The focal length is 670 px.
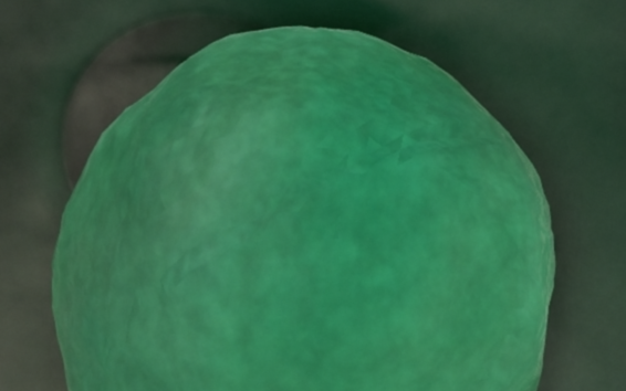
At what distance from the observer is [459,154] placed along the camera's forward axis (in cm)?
6.8

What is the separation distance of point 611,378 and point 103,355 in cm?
7.0

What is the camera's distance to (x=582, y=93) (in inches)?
3.55

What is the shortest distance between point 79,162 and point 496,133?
72mm

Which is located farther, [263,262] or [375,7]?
[375,7]

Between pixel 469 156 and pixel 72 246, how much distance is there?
45mm

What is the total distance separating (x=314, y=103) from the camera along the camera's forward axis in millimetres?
66

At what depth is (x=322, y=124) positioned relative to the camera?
0.213 feet

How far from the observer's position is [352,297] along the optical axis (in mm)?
61

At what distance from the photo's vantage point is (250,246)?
0.062 m

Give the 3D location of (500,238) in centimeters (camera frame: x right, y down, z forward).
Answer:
(1.9, 0.4, 6.8)

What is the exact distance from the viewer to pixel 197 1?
0.342 ft

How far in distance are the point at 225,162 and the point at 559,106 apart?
5.3 cm

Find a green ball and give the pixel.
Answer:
(304,323)

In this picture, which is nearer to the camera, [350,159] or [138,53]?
[350,159]

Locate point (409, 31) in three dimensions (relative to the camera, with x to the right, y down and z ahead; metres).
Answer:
(0.014, -0.024, 0.101)

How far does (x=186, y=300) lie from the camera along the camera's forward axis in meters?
0.063
